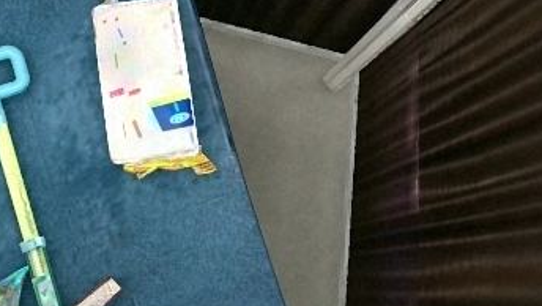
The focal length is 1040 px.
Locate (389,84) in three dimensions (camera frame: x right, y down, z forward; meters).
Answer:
(0.184, -0.106, 1.598)

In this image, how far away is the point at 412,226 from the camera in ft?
4.604

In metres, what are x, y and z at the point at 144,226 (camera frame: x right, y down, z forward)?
(-0.146, 0.085, 1.221)

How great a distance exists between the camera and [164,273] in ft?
3.995

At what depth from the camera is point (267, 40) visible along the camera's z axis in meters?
1.818

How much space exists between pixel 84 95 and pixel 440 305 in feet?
1.613

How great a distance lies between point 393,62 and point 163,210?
523 mm

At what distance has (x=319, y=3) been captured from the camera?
5.153ft

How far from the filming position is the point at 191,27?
1.258m

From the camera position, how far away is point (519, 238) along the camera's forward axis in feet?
3.345

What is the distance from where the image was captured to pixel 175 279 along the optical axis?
1219mm

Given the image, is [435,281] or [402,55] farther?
[402,55]

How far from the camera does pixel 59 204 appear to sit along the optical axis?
3.970ft

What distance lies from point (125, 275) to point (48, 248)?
9.1 cm

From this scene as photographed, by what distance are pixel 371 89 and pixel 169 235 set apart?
610 millimetres

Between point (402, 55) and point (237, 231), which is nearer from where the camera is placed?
point (237, 231)

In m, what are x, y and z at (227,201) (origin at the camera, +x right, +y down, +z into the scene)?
(-0.051, 0.057, 1.239)

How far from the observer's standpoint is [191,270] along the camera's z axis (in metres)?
1.223

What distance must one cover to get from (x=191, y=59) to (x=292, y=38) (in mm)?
568

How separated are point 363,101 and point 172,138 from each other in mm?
647
